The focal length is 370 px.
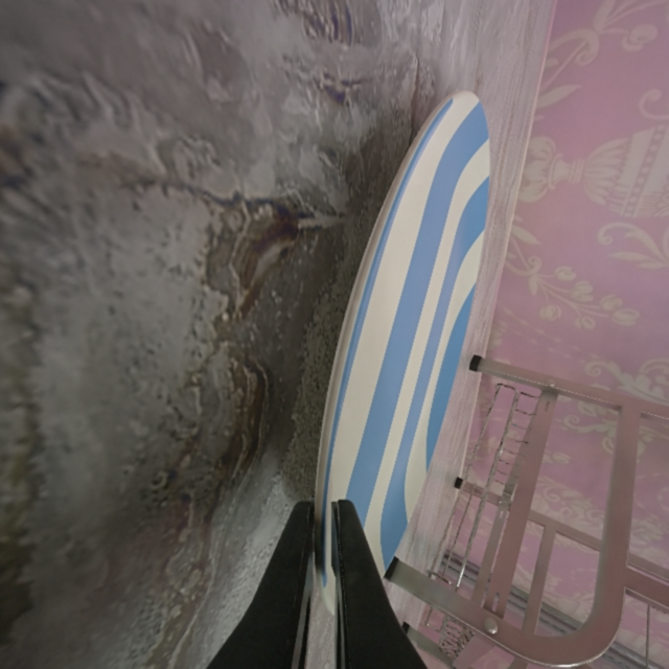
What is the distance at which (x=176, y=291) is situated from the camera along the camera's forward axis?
2.63 inches

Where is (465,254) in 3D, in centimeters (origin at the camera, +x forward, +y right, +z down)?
(21.9, 7.8, -4.7)

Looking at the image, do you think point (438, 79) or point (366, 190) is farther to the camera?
point (438, 79)

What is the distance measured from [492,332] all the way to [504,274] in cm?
9.0

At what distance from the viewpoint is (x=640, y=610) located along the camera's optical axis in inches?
25.80

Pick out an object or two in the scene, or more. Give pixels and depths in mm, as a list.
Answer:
- blue striped plate [390, 394]: 142 mm
- silver dish rack [622, 499]: 285 mm

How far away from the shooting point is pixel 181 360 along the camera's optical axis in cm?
7.2

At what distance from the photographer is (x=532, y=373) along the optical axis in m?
0.381

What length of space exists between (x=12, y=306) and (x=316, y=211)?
67mm

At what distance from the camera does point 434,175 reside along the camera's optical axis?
129mm

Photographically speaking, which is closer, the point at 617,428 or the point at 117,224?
the point at 117,224

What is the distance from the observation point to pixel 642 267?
385mm

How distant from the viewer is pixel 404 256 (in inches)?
4.70

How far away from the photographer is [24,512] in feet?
0.180

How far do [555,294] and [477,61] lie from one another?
34.6 cm

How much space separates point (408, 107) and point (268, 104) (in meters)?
0.071

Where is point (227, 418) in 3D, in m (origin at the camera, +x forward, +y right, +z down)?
(0.088, -0.025, 0.020)

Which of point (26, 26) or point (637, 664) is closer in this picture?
point (26, 26)
